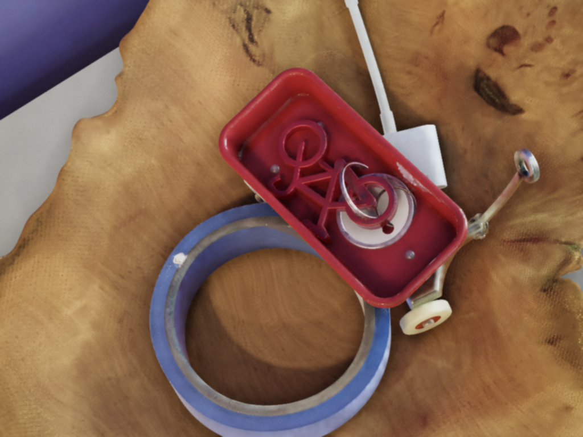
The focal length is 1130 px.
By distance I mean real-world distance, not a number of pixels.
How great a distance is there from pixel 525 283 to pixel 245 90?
0.471 ft

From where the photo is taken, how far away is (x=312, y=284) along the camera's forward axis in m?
0.470

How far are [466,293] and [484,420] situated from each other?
5.4 cm

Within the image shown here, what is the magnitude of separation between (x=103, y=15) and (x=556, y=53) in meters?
0.210

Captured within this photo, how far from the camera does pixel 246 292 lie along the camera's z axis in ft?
1.546

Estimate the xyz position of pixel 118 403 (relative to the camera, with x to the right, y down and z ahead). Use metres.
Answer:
(-0.069, 0.073, 0.448)

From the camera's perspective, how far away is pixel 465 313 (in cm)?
44.6

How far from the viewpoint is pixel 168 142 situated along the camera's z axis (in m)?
0.472

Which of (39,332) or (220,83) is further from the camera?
(220,83)

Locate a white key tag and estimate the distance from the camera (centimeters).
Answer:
(384, 239), 43.7 centimeters

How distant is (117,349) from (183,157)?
0.276 feet

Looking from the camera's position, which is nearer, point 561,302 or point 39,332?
point 561,302

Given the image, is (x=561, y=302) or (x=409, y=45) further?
(x=409, y=45)

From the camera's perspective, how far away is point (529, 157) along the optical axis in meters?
0.391

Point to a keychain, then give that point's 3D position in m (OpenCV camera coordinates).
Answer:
[376, 222], at (0.032, 0.001, 0.433)

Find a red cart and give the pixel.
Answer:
(251, 151)

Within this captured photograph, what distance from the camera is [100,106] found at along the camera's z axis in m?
0.514

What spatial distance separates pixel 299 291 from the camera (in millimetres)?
469

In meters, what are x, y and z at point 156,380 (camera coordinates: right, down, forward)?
(-0.054, 0.066, 0.456)

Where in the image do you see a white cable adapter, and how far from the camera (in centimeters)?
(427,157), 46.2 centimeters

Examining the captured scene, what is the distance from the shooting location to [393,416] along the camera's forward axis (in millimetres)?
438
